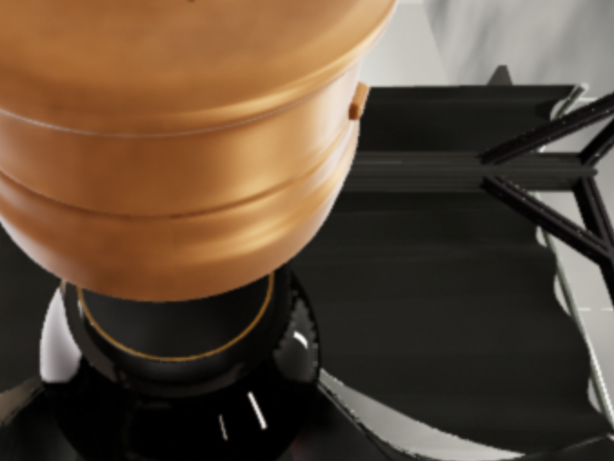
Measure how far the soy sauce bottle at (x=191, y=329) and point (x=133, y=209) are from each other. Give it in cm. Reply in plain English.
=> Point (x=133, y=209) lies at a distance from the soy sauce bottle at (x=191, y=329) of about 2.6 cm.
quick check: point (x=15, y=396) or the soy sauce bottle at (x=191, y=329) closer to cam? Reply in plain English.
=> Between point (x=15, y=396) and the soy sauce bottle at (x=191, y=329), the one closer to the camera is the soy sauce bottle at (x=191, y=329).
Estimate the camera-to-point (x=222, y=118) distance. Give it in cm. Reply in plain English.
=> The estimated depth of point (x=222, y=118) from the camera is 3.0 cm.
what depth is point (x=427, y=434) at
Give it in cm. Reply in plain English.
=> The camera is separated from point (x=427, y=434) by 8.3 cm.
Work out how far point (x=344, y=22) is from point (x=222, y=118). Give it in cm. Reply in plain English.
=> Point (x=344, y=22) and point (x=222, y=118) sit about 1.1 cm from each other.
